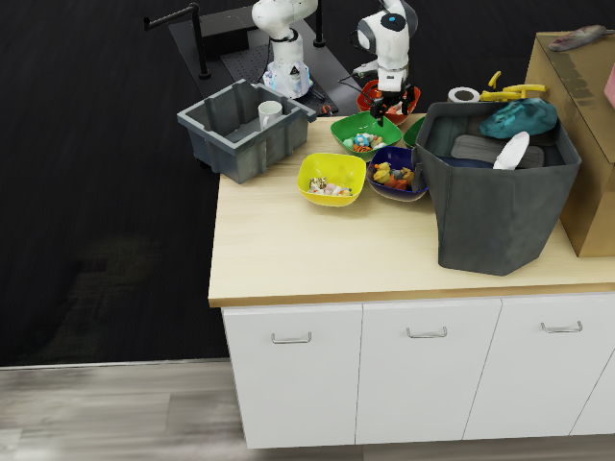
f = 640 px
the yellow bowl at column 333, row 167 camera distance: 2.00 m.
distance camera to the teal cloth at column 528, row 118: 1.65 m.
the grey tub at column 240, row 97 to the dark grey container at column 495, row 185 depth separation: 0.58 m.
